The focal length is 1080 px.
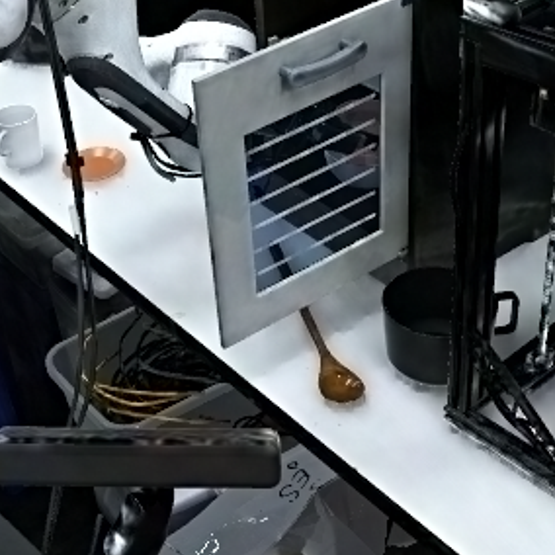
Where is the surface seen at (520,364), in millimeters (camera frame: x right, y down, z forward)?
(265, 94, 1235)

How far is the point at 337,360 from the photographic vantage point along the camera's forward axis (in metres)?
1.288

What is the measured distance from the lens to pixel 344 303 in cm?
138.8

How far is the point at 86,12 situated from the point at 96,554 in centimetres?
144.6

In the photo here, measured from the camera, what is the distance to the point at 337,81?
1116 millimetres

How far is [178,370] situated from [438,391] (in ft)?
1.812

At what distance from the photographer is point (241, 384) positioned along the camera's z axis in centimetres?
129.5

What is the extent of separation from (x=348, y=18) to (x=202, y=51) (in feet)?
0.577

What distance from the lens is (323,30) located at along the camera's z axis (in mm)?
1070

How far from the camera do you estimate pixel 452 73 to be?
120.3cm

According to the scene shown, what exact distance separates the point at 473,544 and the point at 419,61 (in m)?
0.492

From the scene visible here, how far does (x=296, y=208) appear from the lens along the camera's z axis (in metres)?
1.180

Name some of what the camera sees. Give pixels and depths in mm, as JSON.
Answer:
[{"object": "toy oven door", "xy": [319, 98], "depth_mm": 1112}]

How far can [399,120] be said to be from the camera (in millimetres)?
1209

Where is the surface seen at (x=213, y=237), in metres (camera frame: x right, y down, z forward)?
(-0.065, -0.041, 1.110)
